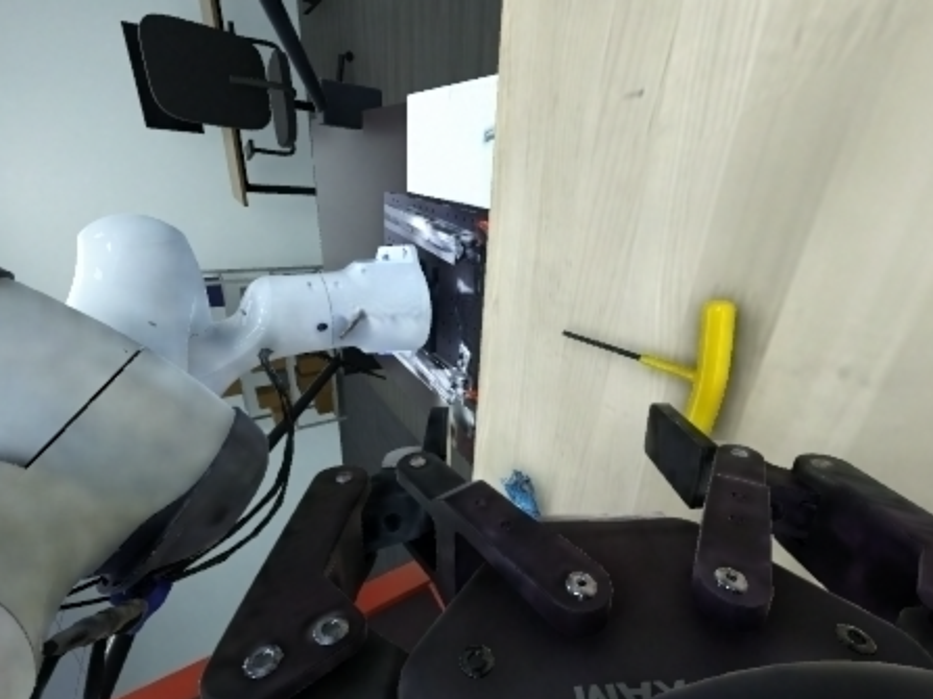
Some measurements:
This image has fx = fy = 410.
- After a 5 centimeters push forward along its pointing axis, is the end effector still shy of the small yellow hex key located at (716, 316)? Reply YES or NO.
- NO
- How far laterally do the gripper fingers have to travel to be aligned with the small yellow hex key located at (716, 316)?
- Right 8.6 centimeters
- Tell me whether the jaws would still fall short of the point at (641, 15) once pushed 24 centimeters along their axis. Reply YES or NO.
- NO
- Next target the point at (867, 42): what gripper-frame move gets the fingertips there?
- Right 11.1 centimeters, up 13.5 centimeters, forward 1.8 centimeters
